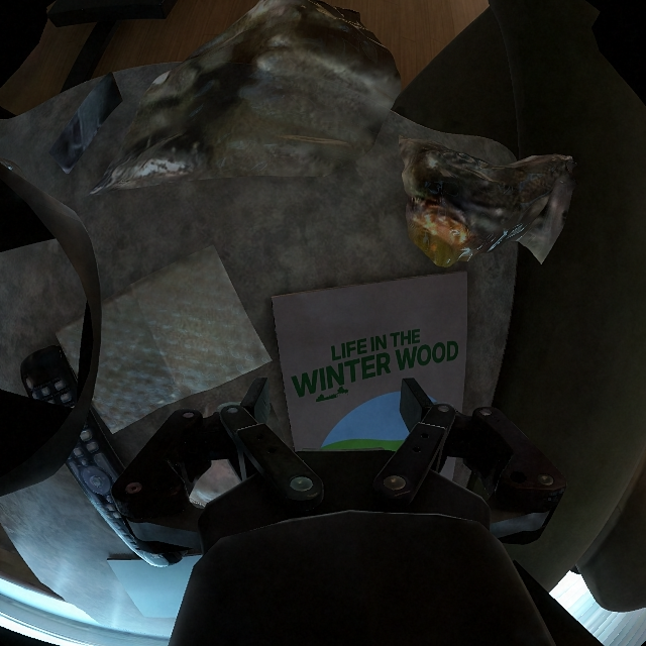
- the crumpled plastic bag seen at column 205, row 118 ↔ point column 330, row 230 distance: 4.3 inches
- the flat translucent packet seen at column 209, row 329 ↔ the crumpled shiny wrapper seen at column 501, row 202 distance: 8.3 inches
- point column 48, row 179 ↔ point column 136, row 100 distance: 3.2 inches
- point column 128, row 30 ↔ point column 374, row 347 distance: 41.5 inches
